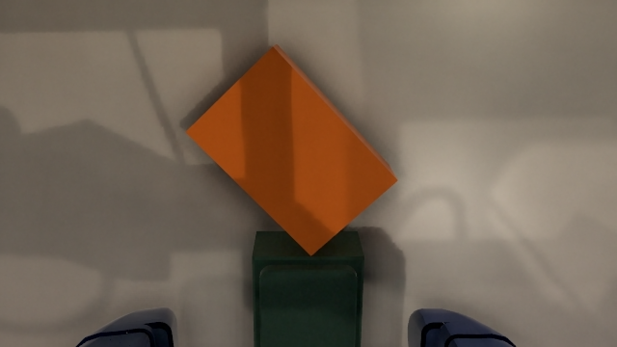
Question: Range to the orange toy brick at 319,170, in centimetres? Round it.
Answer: Somewhere near 7cm.

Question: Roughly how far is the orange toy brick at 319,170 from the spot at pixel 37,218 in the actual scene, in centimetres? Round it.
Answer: About 5cm.

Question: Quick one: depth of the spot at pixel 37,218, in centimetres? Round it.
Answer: Roughly 8cm.

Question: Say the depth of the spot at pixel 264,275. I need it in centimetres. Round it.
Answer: Looks like 8cm.

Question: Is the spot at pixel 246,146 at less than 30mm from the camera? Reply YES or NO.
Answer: NO

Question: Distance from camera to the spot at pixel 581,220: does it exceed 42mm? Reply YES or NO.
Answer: YES

